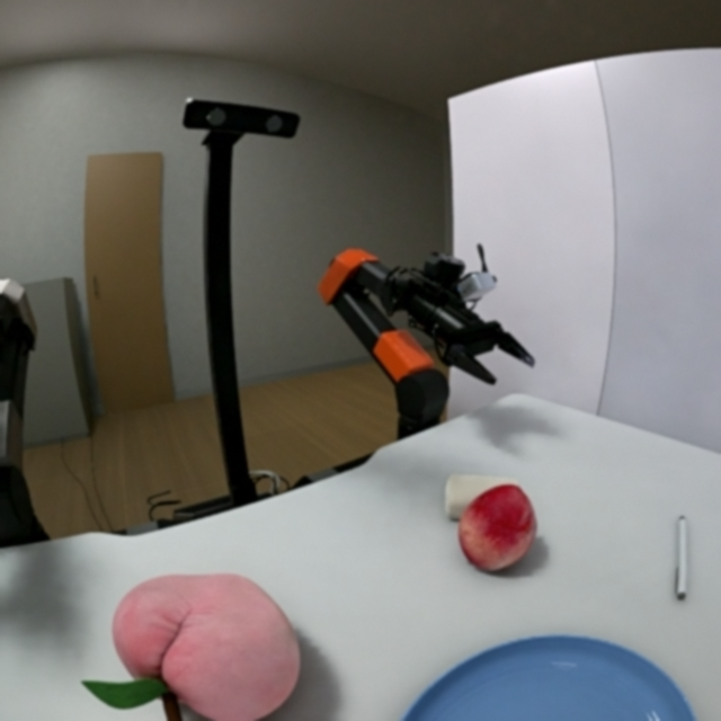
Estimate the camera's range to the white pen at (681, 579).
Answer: 19.5 centimetres
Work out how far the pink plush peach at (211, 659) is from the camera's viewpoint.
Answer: 12.3 centimetres
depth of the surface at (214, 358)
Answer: 41.8 centimetres
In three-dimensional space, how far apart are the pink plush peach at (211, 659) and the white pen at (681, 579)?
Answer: 38.5 centimetres
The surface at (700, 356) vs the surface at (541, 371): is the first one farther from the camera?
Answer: no
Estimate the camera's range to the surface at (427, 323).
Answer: 55.8 centimetres
